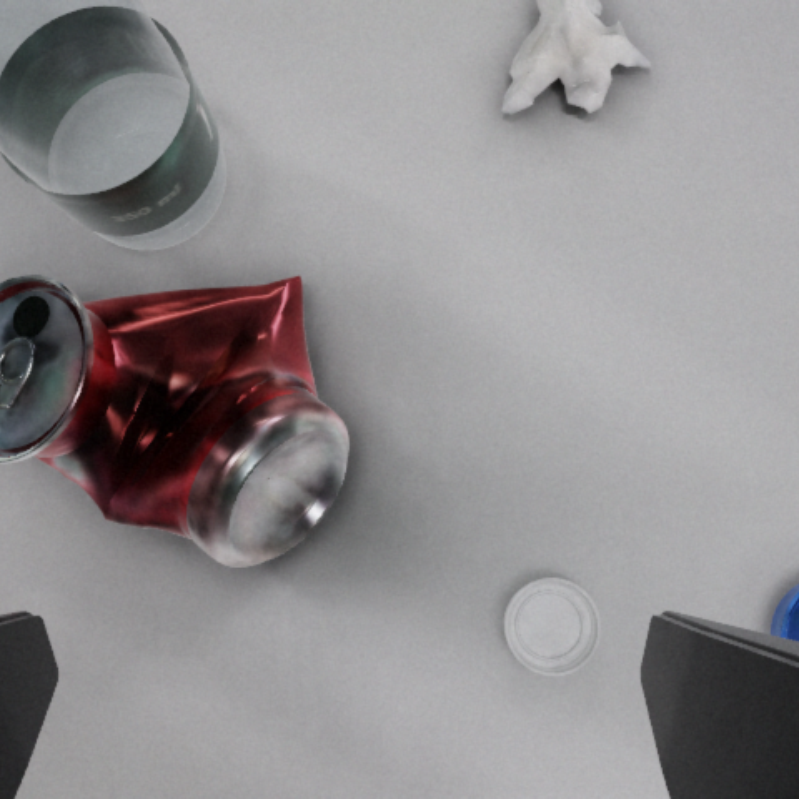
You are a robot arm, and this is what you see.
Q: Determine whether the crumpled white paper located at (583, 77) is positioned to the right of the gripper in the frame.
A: yes
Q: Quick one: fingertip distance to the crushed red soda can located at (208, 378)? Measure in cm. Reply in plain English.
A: Distance is 20 cm.
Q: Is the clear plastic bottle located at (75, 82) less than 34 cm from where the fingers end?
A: yes
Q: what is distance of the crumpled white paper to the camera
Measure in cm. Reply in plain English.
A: Maybe 34 cm.
